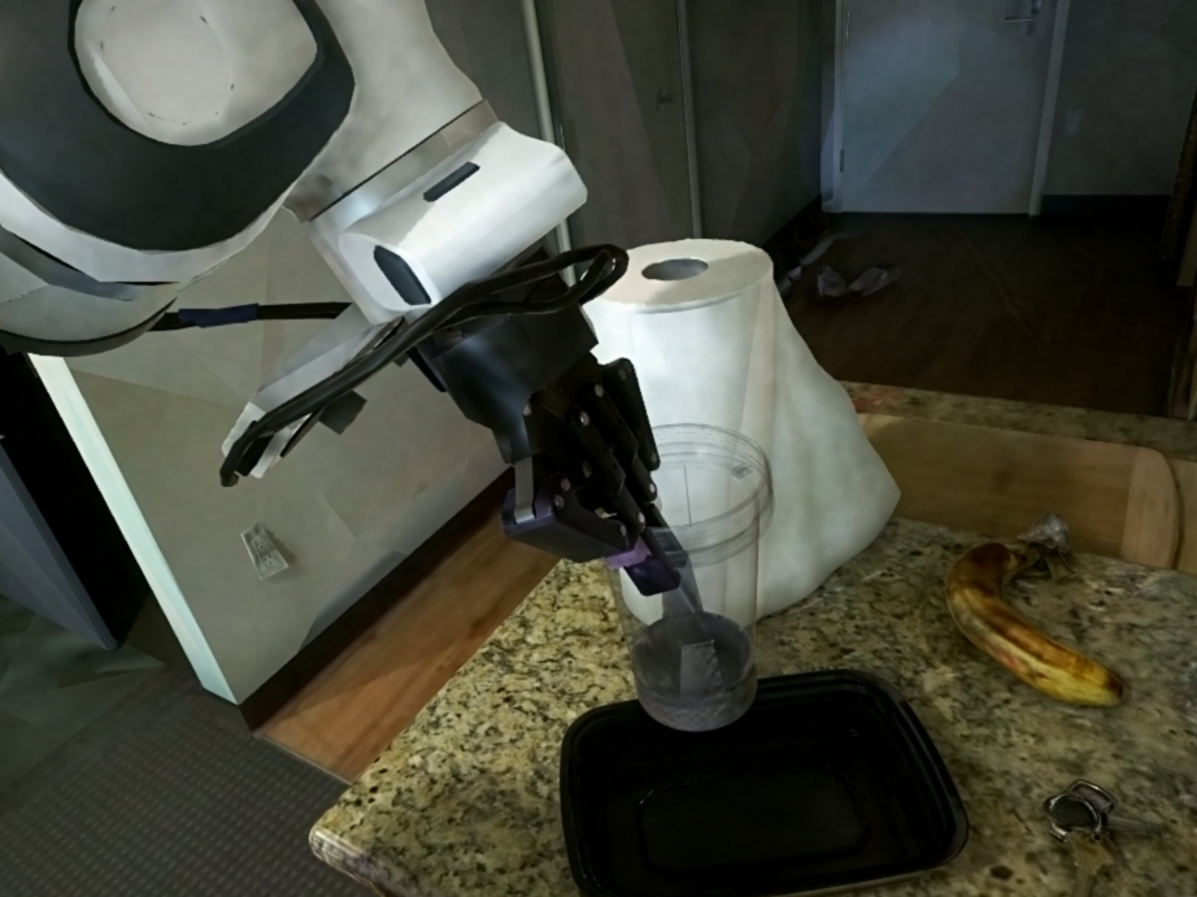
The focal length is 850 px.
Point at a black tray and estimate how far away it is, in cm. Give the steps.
Pixel: (777, 824)
Opposite edges: (562, 825), (945, 763)
Size in the image = √((945 − 562)² + (825 − 763)²) = 388 px
Physical size ≈ 23.0 cm
Depth = focal length × physical size ÷ size in the image = 850 × 23.0 ÷ 388 = 50.4 cm
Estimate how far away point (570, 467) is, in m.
0.36
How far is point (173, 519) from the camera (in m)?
1.74
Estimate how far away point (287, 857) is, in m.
1.72
